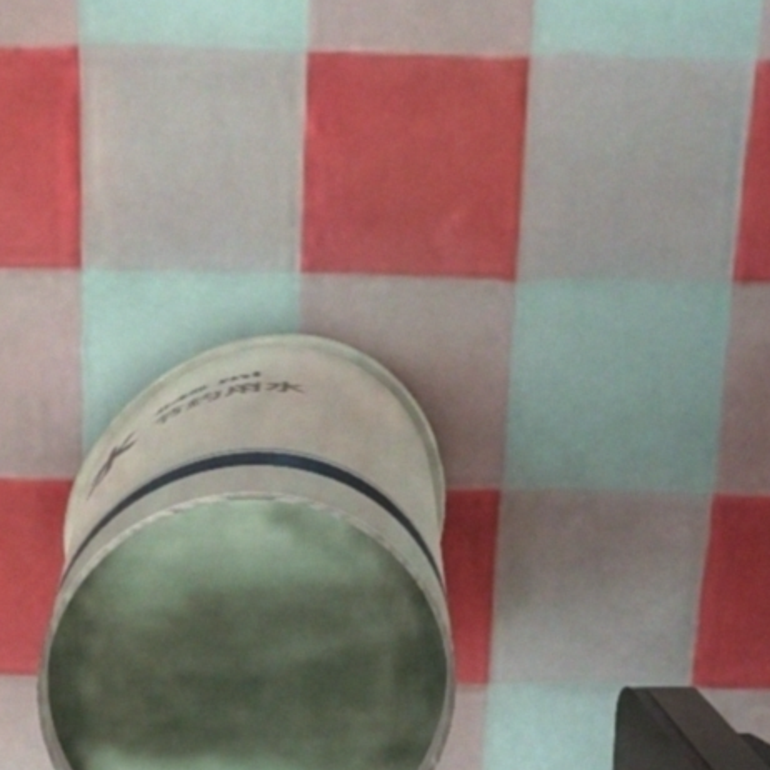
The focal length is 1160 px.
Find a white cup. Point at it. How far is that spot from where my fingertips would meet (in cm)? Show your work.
Where the fingertips would meet: at (251, 758), depth ≈ 12.7 cm
White cup: at (225, 519), depth ≈ 14.3 cm
Forward = object depth - fingertip depth = 14.3 - 12.7 = 1.6 cm
Right of the fingertips ≈ -0.3 cm
Down from the fingertips ≈ -2.5 cm
Distance = √(forward² + right² + down²) = √(1.6² + (-0.3)² + (-2.5)²) = 3.0 cm
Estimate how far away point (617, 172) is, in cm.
21.5
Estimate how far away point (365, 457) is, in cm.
16.5
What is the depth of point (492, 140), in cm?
21.5
